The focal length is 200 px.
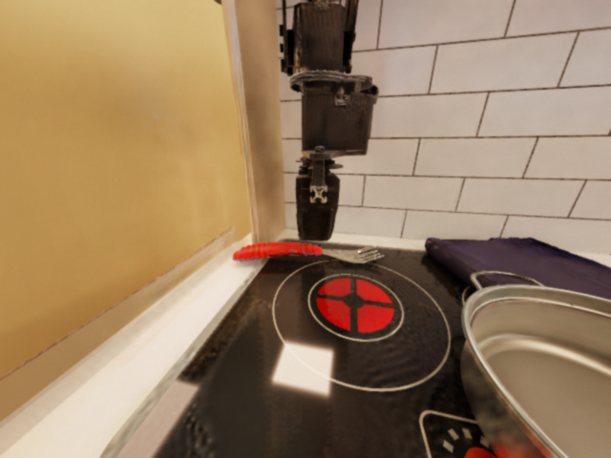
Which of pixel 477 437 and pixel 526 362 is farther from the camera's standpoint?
pixel 526 362

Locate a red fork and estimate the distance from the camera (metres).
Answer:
(274, 250), 0.176 metres

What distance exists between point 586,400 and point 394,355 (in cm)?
7.0

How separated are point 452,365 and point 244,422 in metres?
0.094

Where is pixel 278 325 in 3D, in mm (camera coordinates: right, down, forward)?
(-16, 56, 116)

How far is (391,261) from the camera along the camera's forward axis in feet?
0.598

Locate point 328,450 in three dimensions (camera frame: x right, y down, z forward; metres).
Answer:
(0.008, 0.074, 0.068)

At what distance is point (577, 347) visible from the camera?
0.097 metres

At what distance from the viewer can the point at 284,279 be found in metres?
0.158

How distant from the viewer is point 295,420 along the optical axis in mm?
76

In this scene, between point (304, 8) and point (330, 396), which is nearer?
point (330, 396)

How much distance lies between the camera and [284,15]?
0.386 feet

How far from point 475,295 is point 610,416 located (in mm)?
55

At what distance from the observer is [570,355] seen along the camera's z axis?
0.316ft

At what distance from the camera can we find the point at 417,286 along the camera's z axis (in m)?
0.149

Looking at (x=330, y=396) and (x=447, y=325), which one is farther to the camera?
(x=447, y=325)

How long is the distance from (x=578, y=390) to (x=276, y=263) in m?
0.172

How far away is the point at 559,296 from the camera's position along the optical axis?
0.096m
